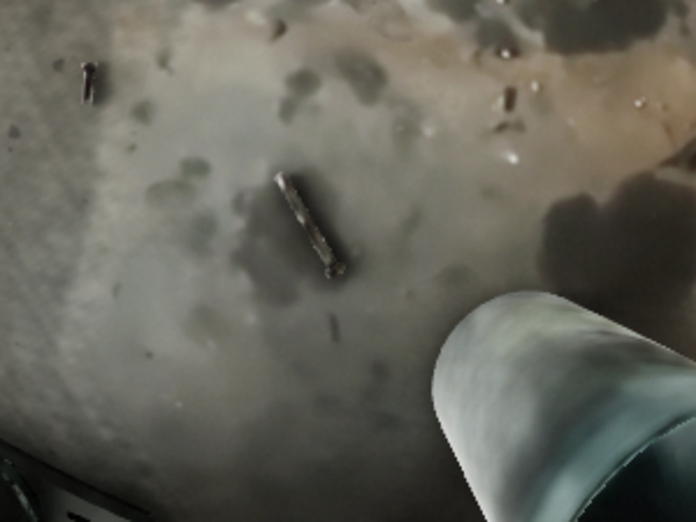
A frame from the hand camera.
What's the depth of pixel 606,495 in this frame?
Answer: It's roughly 106 mm from the lens.
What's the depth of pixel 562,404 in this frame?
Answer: It's roughly 136 mm from the lens.
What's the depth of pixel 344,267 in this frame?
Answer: It's roughly 240 mm from the lens.
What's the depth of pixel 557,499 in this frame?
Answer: It's roughly 111 mm from the lens.
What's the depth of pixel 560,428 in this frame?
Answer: It's roughly 128 mm from the lens.
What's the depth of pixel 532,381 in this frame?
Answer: It's roughly 158 mm from the lens.
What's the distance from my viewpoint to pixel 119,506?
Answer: Depth: 242 mm.
